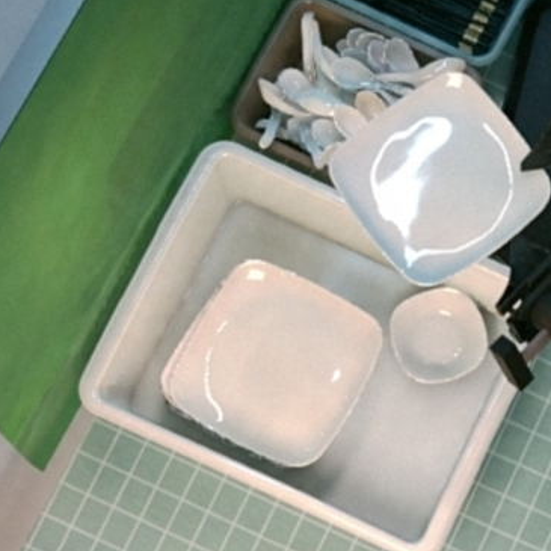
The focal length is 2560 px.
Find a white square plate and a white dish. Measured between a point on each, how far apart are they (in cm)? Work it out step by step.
White square plate: pixel (471, 181), depth ~ 337.0 cm
White dish: pixel (420, 337), depth ~ 351.5 cm
Difference across the image ~ 22.7 cm
Depth difference = 351.5 - 337.0 = 14.5 cm
Total distance = sqrt(difference across the image**2 + depth difference**2) = sqrt(22.7**2 + 14.5**2) = 26.9 cm
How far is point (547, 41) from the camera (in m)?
3.65
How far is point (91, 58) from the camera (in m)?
2.86
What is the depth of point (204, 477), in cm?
347.1
